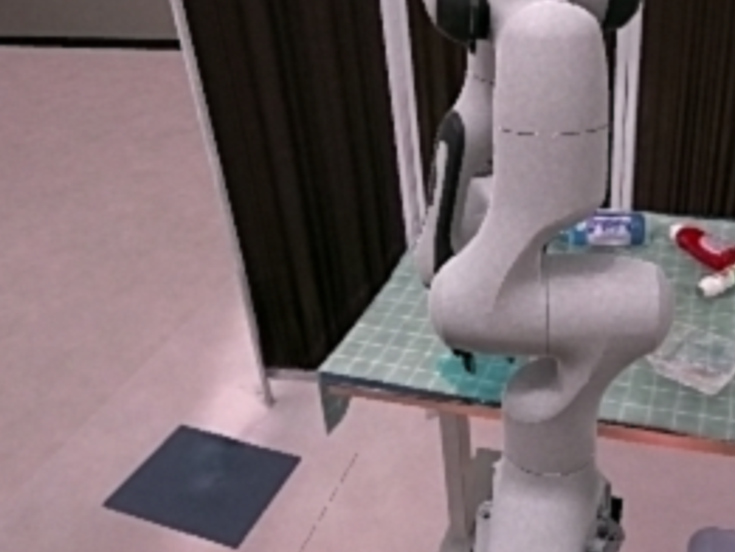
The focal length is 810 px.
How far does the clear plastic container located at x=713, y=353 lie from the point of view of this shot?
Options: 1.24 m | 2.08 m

1.24 m

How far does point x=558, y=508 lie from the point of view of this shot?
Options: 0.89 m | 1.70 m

0.89 m

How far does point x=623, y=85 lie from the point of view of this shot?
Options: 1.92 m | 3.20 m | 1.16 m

1.92 m

